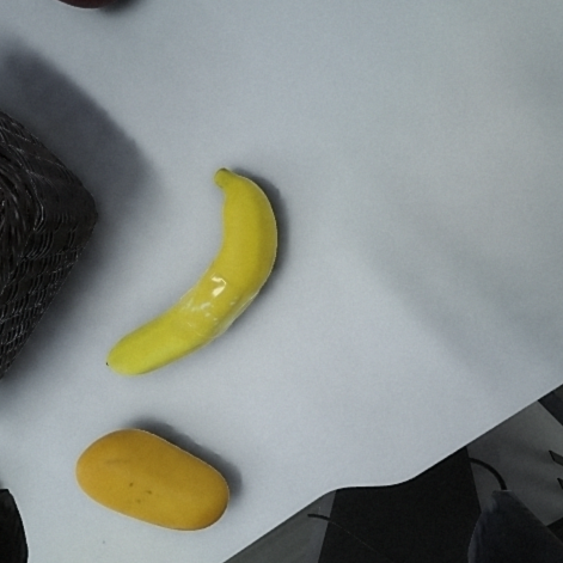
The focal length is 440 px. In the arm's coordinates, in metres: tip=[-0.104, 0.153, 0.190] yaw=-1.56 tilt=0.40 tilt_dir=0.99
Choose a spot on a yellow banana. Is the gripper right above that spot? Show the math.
Yellow banana: at (150, 344)
Spot straight below the gripper: (355, 306)
Offset right in the image ≈ -0.133 m
Offset up in the image ≈ -0.030 m
Image right, in the arm's axes = (cos(yaw), sin(yaw)) = (cos(-1.56), sin(-1.56)) = (0.011, -1.000)
Image up, in the arm's axes = (-sin(yaw), cos(yaw)) = (1.000, 0.011)
Move = offset right × image right + offset up × image up = -0.133 × (0.011, -1.000) + (-0.030) × (1.000, 0.011) = (-0.031, 0.133) m
Target = tip + move = (-0.104, 0.153) + (-0.031, 0.133) = (-0.135, 0.286) m
Length of the move = √((-0.031)² + 0.133²) = 0.137 m
Lined up (within 0.02 m)? 0.137 ≥ 0.02, so no
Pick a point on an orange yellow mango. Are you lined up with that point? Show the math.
Orange yellow mango: at (147, 466)
Spot straight below the gripper: (355, 306)
Offset right in the image ≈ -0.139 m
Offset up in the image ≈ -0.123 m
Image right, in the arm's axes = (cos(yaw), sin(yaw)) = (cos(-1.56), sin(-1.56)) = (0.011, -1.000)
Image up, in the arm's axes = (-sin(yaw), cos(yaw)) = (1.000, 0.011)
Move = offset right × image right + offset up × image up = -0.139 × (0.011, -1.000) + (-0.123) × (1.000, 0.011) = (-0.125, 0.138) m
Target = tip + move = (-0.104, 0.153) + (-0.125, 0.138) = (-0.229, 0.291) m
Length of the move = √((-0.125)² + 0.138²) = 0.186 m
Lined up (within 0.02 m)? 0.186 ≥ 0.02, so no
